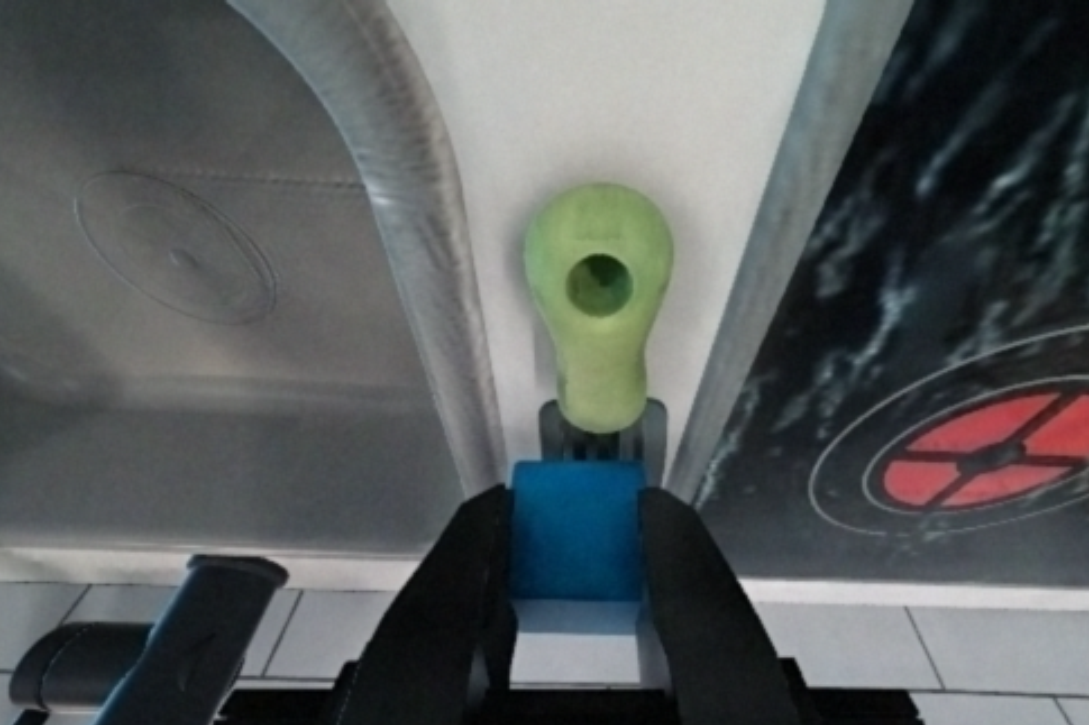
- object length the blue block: 0.039 m.
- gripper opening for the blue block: 0.025 m.
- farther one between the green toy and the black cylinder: The black cylinder.
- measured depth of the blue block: 0.086 m.
